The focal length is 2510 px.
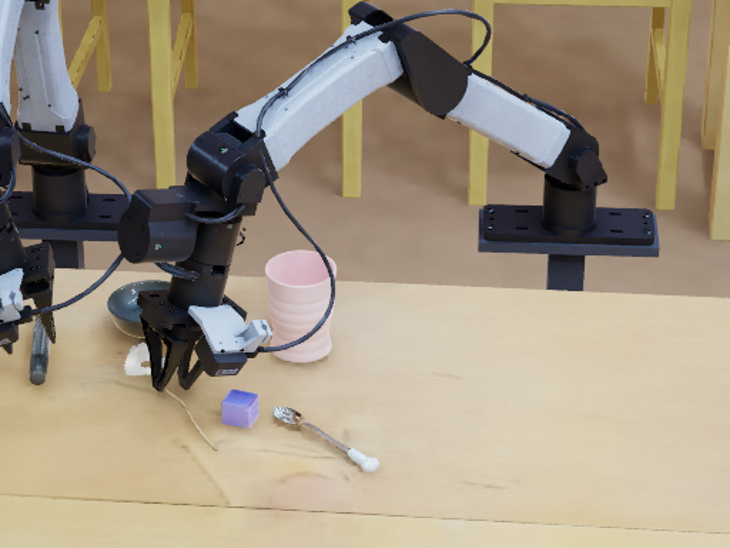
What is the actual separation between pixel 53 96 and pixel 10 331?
356mm

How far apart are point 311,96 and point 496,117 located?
0.27 metres

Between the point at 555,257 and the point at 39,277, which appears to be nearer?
the point at 39,277

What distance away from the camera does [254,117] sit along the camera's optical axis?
2574 mm

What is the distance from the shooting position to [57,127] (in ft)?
9.34

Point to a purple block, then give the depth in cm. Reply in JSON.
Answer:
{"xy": [244, 407], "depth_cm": 260.6}

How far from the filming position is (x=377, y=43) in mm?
2602

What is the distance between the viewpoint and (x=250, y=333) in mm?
2573

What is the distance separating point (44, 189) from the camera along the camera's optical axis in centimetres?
292.5

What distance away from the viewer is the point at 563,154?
9.321ft

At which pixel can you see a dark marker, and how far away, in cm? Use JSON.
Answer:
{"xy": [39, 366], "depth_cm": 268.6}

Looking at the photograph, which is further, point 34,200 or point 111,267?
point 34,200

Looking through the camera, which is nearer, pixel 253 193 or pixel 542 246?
pixel 253 193

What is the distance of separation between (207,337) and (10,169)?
263 millimetres

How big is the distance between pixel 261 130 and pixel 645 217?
59.7 cm

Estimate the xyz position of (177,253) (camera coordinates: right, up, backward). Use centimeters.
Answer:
(-19.0, 2.1, -254.8)

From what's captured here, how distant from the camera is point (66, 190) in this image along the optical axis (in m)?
2.92

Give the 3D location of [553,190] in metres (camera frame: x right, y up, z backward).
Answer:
(0.218, 0.096, -2.899)

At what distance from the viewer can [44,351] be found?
106.77 inches

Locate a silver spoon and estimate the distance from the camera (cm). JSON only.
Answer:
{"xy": [358, 457], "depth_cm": 256.3}
